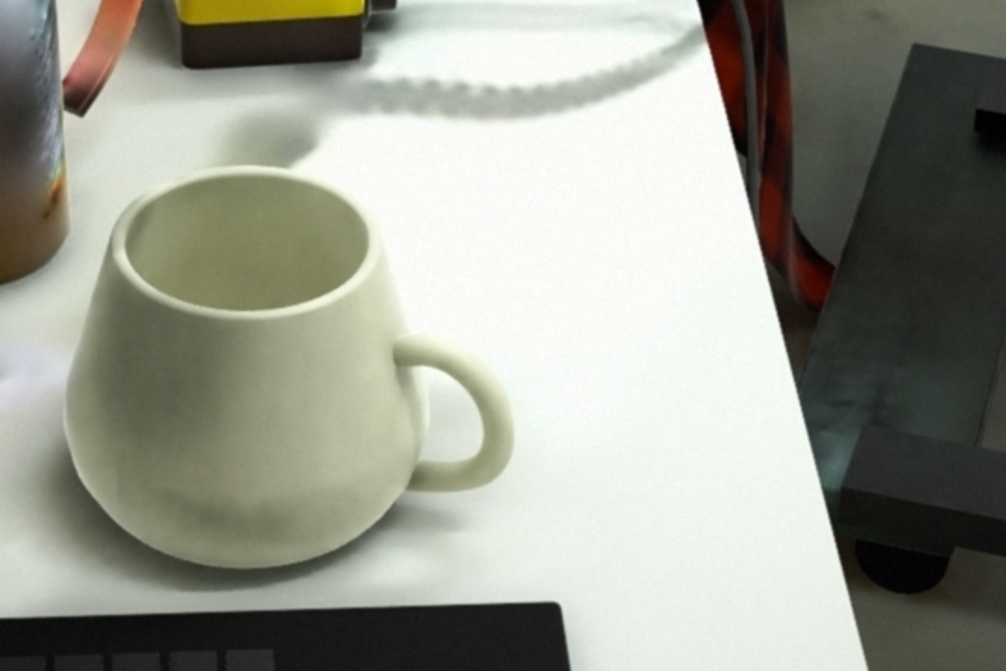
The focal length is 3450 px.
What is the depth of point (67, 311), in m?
1.263
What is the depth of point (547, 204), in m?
1.340
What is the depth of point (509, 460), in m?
1.155
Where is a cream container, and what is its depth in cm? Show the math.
Position in the image: (229, 386)
Endpoints: (184, 174), (340, 546)
Size in the image = sqrt((340 - 184)^2 + (546 - 174)^2) = 403 px
True size ≈ 13.6 cm
Distance = focal length * true size / size in the image = 3450 * 13.6 / 403 = 116.4 cm
